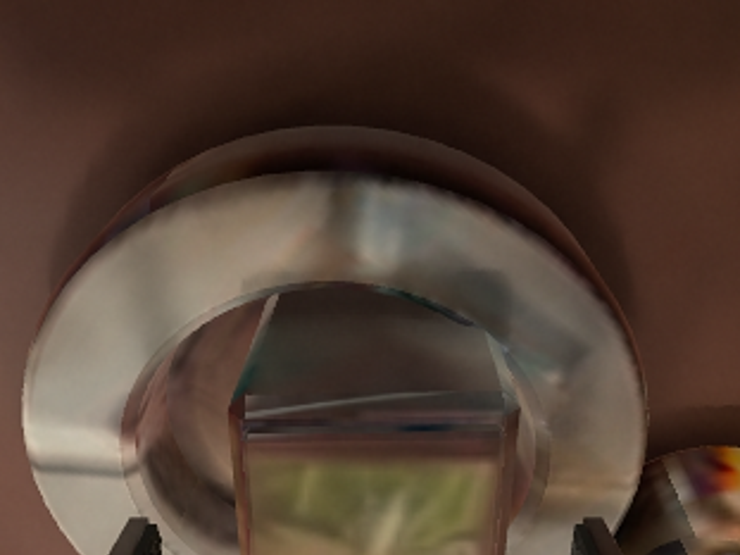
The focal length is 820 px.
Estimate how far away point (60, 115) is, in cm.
19.4
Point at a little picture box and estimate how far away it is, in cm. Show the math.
Location: (322, 413)
Edge pixels: (231, 462), (513, 462)
Size in the image = 513 - 231 = 282 px
True size ~ 5.8 cm
Distance from the camera = focal length * true size / size in the image = 820 * 5.8 / 282 = 16.9 cm
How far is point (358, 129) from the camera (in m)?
0.19
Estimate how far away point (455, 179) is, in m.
0.17
